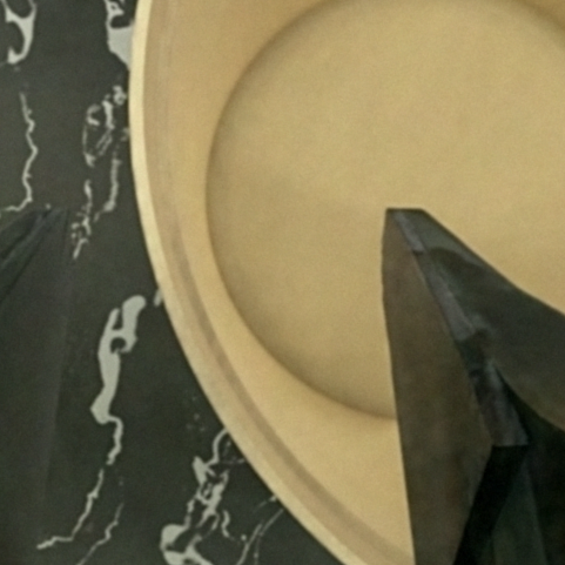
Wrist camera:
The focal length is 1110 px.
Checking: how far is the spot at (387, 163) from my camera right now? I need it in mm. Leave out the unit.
471

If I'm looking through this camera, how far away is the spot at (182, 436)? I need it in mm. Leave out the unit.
465

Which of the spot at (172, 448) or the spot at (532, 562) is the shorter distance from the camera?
spot at (532, 562)

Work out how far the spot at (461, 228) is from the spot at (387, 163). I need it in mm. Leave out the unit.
42

